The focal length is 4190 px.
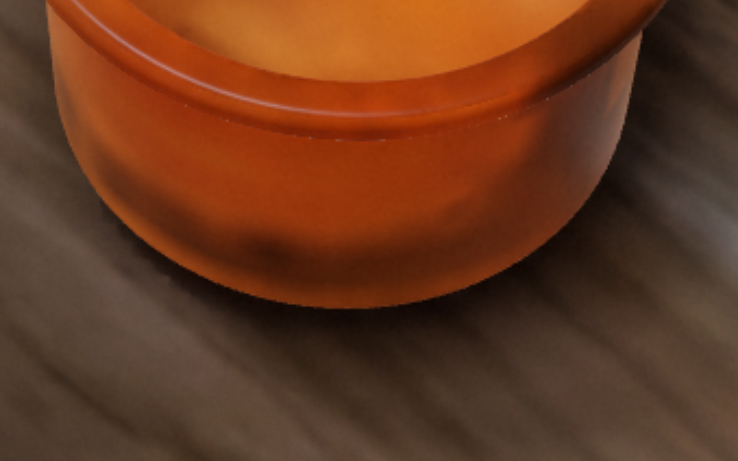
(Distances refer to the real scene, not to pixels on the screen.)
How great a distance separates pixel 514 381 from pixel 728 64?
39 mm

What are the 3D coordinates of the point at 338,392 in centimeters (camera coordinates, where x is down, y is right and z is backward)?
(1.4, -0.3, -36.1)

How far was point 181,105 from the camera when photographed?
0.34 meters

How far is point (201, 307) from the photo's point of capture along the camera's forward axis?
1.199ft

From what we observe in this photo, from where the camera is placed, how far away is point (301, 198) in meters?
0.35

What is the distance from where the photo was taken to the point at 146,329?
1.194 feet

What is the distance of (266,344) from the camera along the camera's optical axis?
364 millimetres

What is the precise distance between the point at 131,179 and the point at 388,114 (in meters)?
0.04

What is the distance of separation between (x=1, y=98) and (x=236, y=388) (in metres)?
0.04

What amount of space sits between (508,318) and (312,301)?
18 mm

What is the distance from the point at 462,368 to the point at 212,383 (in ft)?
0.07

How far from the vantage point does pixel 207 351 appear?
1.191ft

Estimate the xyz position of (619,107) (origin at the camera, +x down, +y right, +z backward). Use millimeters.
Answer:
(-11, 22, -362)

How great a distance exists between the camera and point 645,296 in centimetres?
36.7

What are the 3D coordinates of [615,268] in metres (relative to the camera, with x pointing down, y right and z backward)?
(0.003, 0.022, -0.369)

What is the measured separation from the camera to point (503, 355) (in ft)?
1.19

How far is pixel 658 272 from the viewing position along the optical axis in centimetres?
36.9
